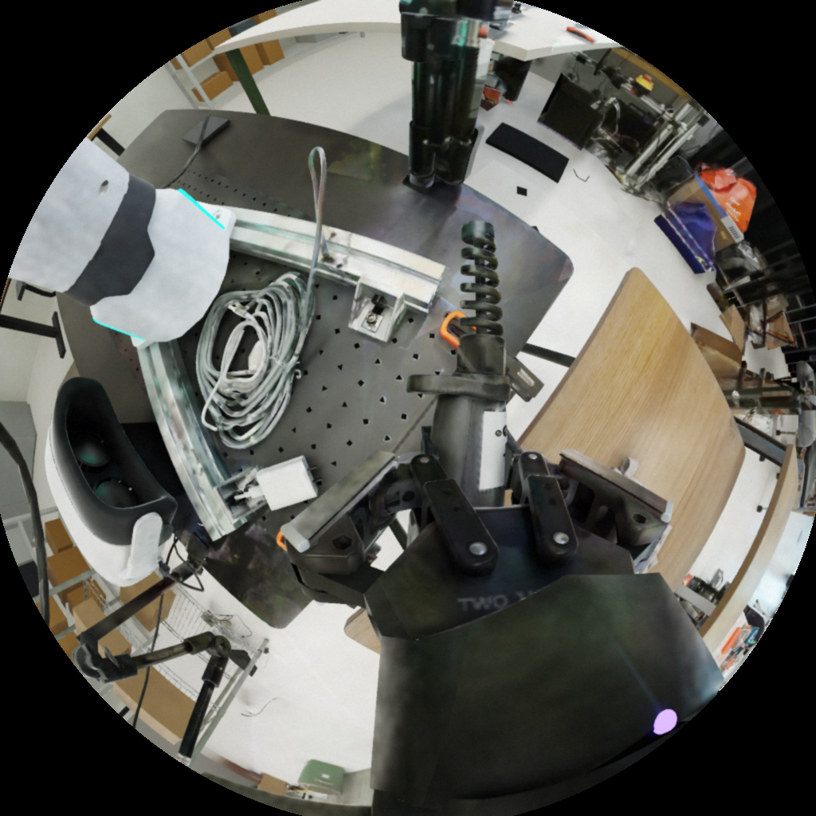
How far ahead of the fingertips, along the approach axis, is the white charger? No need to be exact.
It's 0.05 meters.
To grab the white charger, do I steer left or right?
Looks like left.
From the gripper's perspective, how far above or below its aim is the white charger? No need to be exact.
Move 0.07 meters down.
